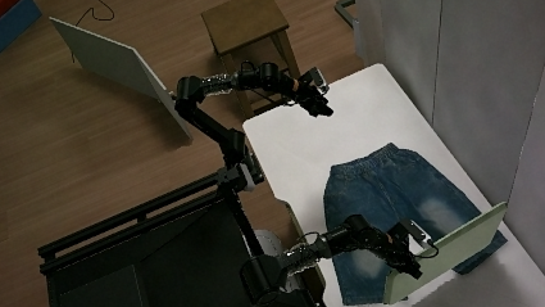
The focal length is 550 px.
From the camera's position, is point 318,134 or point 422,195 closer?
point 422,195

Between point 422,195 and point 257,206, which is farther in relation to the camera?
point 257,206

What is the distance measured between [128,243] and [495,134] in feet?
4.04

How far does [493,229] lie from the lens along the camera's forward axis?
1.49 meters

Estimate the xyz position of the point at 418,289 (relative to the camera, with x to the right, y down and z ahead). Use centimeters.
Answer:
(43.2, 40.2, 160.6)

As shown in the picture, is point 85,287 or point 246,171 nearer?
point 246,171

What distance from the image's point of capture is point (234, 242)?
5.924 ft

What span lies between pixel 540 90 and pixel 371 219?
692mm

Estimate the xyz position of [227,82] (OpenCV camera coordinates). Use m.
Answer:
(-0.129, -0.201, 1.562)

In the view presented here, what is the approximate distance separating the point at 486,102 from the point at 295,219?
720 mm

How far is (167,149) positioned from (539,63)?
220.7cm

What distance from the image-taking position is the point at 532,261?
5.208 feet

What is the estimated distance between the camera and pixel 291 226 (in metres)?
2.61

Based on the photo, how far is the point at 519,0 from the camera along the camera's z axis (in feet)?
3.86

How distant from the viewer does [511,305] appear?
1528 mm

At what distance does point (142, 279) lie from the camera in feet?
5.87

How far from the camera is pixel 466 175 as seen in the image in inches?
70.67
